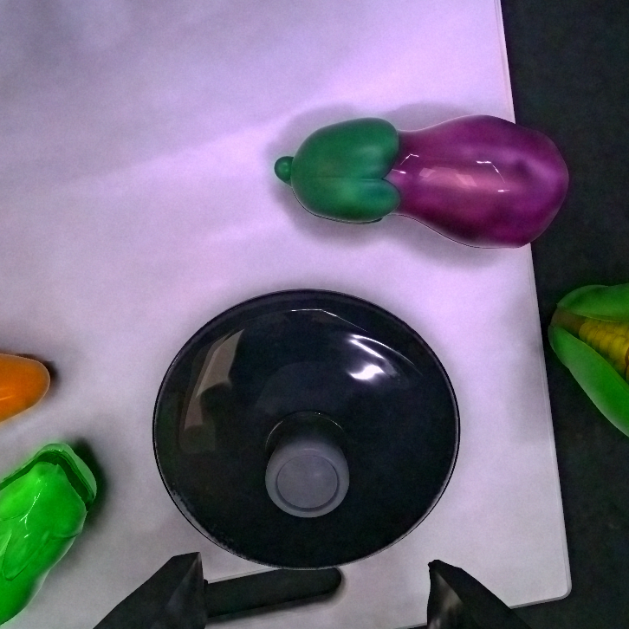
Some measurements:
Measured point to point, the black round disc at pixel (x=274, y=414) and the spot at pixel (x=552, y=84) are 15.3 centimetres apart.
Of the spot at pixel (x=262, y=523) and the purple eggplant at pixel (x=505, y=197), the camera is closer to the purple eggplant at pixel (x=505, y=197).
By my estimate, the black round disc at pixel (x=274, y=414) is 12.5 centimetres from the camera.
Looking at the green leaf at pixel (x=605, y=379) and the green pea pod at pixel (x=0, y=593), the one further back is the green pea pod.
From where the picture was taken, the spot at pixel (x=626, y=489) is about 15.5 centimetres away.
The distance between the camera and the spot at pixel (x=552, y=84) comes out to 10.7 centimetres.
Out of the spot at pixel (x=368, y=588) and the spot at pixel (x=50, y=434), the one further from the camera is the spot at pixel (x=368, y=588).
